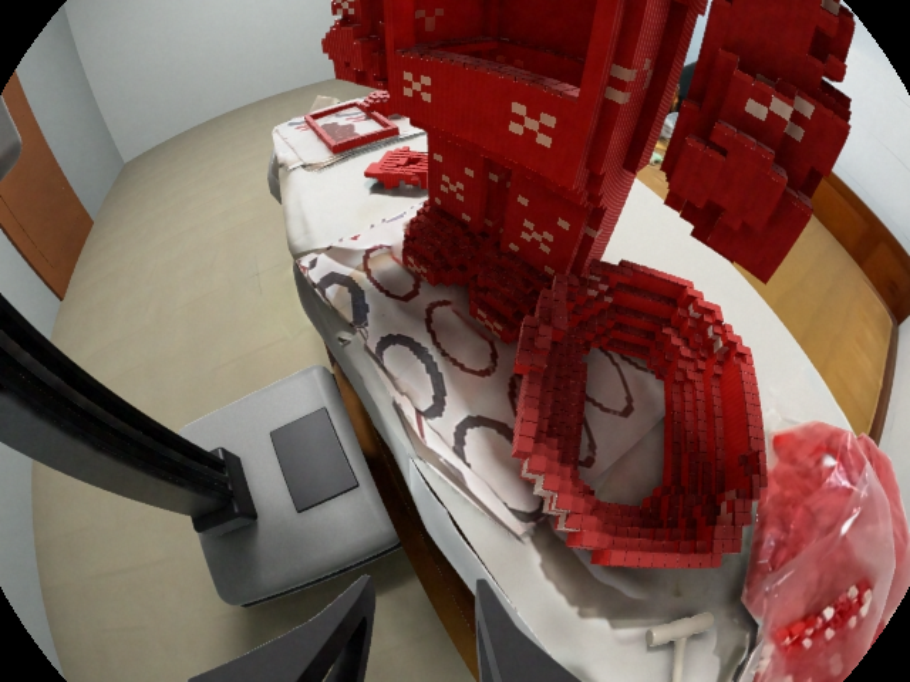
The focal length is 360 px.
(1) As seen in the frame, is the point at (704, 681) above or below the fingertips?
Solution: below
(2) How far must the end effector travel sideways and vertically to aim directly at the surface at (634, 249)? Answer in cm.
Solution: right: 17.8, then up: 14.0
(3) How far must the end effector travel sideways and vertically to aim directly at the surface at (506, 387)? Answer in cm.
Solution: right: 4.2, then up: 3.9
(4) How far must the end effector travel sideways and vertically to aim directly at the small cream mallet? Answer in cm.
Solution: right: 13.4, then down: 7.6
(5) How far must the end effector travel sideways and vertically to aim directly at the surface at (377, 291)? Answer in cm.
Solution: left: 4.6, then up: 9.7
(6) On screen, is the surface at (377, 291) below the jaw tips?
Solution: no
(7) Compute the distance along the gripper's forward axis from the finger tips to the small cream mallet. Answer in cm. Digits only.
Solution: 1.2
